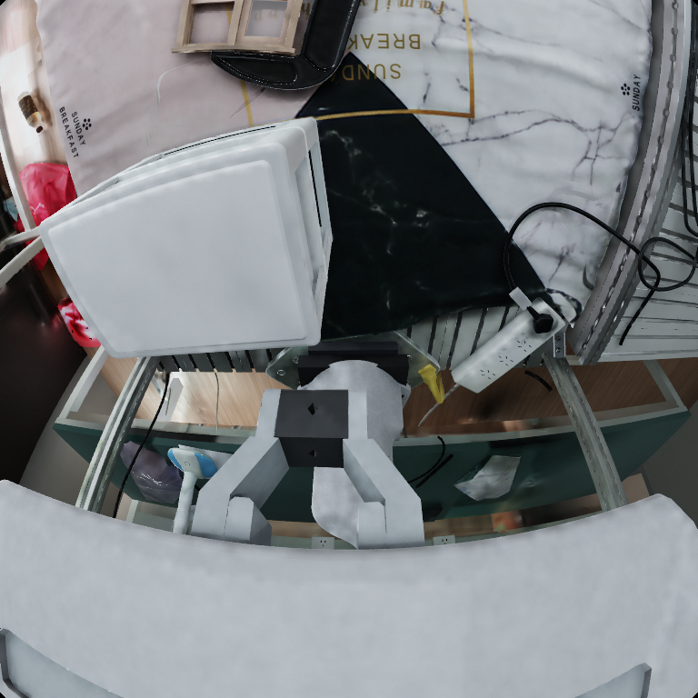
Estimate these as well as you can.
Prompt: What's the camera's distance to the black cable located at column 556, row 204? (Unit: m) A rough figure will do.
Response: 0.36 m.

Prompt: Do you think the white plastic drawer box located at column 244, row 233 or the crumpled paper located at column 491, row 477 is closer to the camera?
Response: The white plastic drawer box.

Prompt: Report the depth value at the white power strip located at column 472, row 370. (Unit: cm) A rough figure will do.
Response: 56 cm.

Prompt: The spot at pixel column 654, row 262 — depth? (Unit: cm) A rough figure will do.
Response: 34 cm.

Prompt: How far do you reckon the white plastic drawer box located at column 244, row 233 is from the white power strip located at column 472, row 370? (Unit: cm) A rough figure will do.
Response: 46 cm.

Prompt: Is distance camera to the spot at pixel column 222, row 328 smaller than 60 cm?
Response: Yes.

